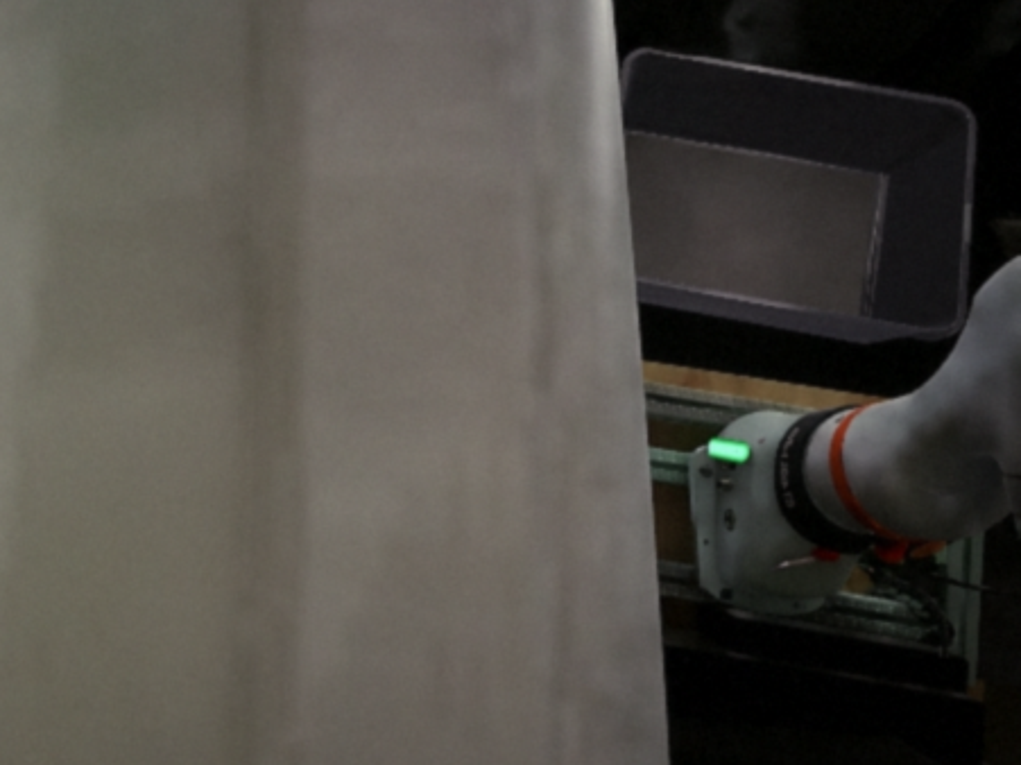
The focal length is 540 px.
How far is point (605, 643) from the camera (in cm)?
7.6
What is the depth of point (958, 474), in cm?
37.1
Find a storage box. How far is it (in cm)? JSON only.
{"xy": [802, 173], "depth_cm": 100.5}
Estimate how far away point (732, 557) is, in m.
0.572
